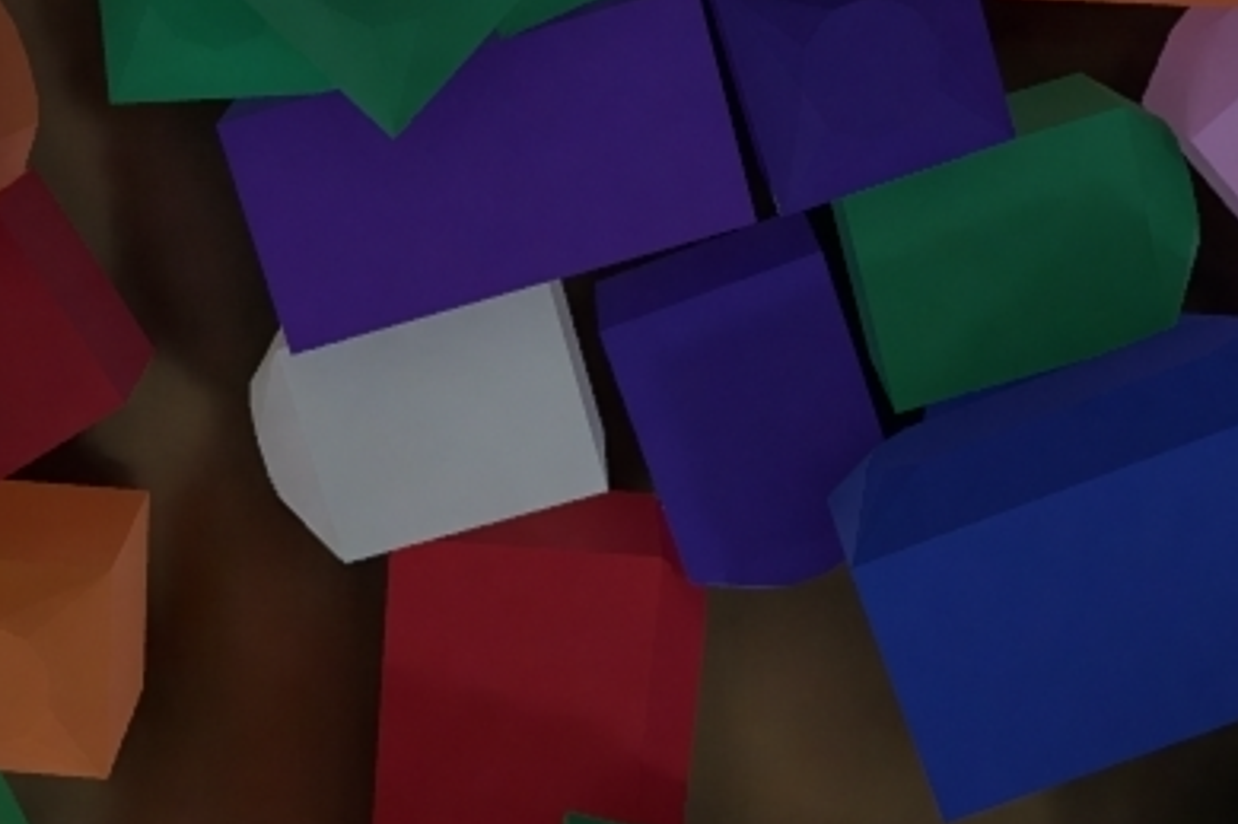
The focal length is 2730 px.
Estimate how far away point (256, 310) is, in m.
0.102
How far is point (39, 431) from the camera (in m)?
0.095
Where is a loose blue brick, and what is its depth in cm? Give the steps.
Location: (1185, 536)
Edge pixels: (1056, 369), (1186, 737)
Size in the image = √((1186 − 1056)² + (737 − 369)²) = 390 px
Real size ≈ 1.3 cm
Depth = focal length × real size / size in the image = 2730 × 1.3 / 390 = 9.1 cm
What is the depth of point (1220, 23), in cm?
9.0
